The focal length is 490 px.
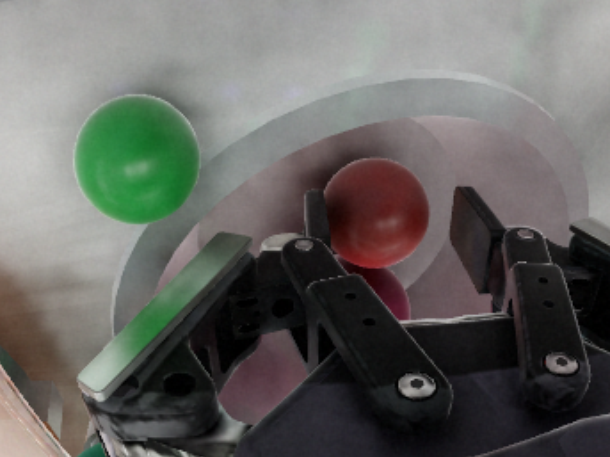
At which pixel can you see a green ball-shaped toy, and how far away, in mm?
[132, 166], 87 mm

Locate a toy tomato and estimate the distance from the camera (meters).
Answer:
(376, 221), 0.156 meters

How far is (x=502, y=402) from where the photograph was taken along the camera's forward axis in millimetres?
76

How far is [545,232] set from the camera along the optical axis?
0.172 metres

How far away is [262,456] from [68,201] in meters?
0.077

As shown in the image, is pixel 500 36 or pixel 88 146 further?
pixel 500 36

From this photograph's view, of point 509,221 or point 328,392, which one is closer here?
point 328,392

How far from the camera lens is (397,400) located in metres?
0.071

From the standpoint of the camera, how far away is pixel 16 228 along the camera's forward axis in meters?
0.111

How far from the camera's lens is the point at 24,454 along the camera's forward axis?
138mm

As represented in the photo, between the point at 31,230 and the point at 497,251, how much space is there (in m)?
0.125

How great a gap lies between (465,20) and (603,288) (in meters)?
0.082

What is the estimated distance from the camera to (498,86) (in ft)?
0.387

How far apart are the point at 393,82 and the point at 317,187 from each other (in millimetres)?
83

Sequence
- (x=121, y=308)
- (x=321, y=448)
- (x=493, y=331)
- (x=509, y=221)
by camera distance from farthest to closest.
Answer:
(x=509, y=221) → (x=121, y=308) → (x=493, y=331) → (x=321, y=448)

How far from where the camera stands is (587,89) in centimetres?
13.0

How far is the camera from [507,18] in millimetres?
110

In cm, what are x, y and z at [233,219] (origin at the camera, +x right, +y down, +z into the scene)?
(-2.7, -0.3, 18.7)

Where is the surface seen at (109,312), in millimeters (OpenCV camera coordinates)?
(-57, 26, 134)
